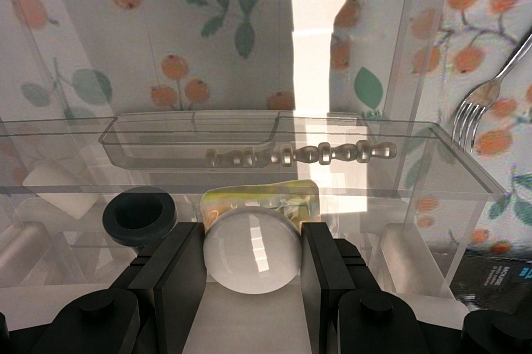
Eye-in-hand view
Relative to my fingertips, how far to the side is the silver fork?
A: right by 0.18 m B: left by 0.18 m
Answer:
A: right by 0.18 m
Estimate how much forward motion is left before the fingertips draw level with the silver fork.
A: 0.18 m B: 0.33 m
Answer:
A: 0.18 m
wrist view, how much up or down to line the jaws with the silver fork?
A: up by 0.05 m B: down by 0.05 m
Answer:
A: up by 0.05 m
